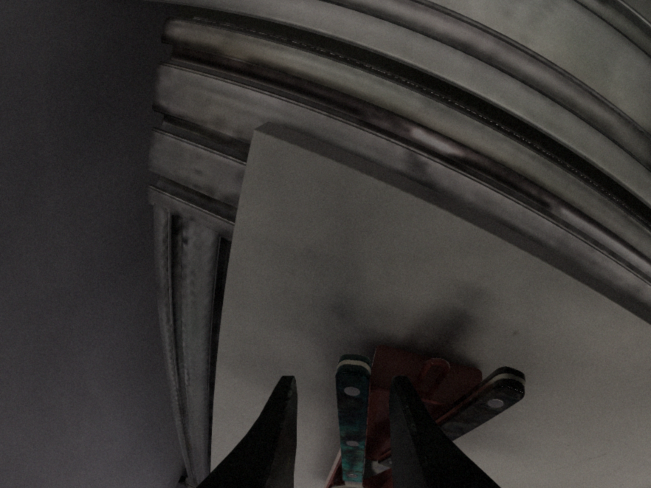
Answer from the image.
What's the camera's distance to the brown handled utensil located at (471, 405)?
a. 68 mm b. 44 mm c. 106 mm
c
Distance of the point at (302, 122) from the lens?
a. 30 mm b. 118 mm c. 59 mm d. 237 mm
b
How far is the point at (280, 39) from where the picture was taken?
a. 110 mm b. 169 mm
a
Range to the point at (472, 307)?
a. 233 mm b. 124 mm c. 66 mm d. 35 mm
b
